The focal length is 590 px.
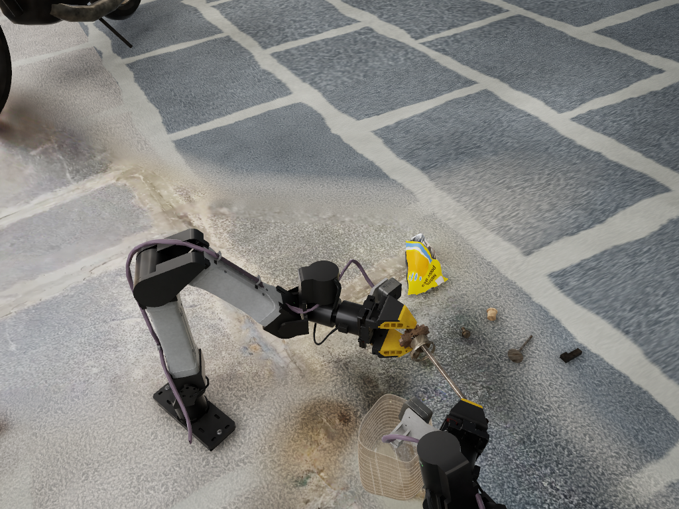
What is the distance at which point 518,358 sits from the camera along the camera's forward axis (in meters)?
1.250

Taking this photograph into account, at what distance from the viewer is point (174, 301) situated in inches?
38.77

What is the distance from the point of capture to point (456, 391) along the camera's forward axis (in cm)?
97.7

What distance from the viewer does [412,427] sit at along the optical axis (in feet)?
2.950

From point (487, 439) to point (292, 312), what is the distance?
1.324 feet

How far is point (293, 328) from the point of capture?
3.531ft

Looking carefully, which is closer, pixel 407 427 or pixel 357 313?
pixel 407 427

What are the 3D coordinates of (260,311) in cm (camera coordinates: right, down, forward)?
(-14.0, 10.0, 104.7)

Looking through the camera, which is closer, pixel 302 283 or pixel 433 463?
pixel 433 463

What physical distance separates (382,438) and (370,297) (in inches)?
11.46

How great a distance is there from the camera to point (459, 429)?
2.825 ft

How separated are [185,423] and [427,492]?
595 millimetres

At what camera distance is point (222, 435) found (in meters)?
1.166

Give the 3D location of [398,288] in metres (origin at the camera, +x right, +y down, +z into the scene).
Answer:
(0.111, 0.064, 1.118)

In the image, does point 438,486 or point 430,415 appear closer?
point 438,486

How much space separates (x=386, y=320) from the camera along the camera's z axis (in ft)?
3.356

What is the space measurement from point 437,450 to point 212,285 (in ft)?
1.485
